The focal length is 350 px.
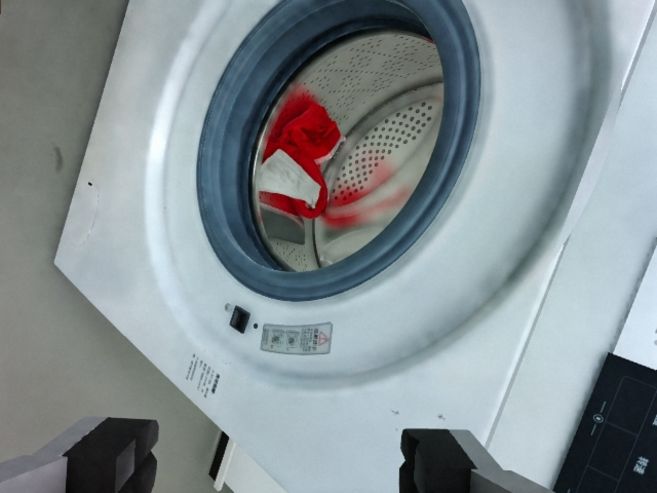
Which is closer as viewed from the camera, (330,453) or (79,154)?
(330,453)

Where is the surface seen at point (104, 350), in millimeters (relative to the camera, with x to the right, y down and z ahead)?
(-478, 222, 757)

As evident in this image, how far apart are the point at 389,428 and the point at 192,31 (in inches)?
19.92

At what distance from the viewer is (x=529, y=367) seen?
21.1 cm

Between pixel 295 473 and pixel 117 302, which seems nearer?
pixel 295 473

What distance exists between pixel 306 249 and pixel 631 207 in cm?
60.4

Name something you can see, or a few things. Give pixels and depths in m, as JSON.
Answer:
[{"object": "garment", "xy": [306, 178], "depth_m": 0.667}]

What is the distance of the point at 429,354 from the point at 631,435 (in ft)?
0.360

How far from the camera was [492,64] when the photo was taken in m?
0.259

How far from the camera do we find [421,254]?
26.9 cm

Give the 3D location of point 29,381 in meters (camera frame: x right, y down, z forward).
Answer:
(-0.558, 0.252, 0.662)

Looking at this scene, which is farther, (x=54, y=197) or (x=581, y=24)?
(x=54, y=197)

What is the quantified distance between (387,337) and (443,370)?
0.171 feet

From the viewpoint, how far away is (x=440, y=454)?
0.226 ft

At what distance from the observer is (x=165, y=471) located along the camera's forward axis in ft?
3.299

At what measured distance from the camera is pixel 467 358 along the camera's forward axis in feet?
0.747

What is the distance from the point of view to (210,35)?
463mm

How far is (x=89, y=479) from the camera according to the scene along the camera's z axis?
2.43 inches
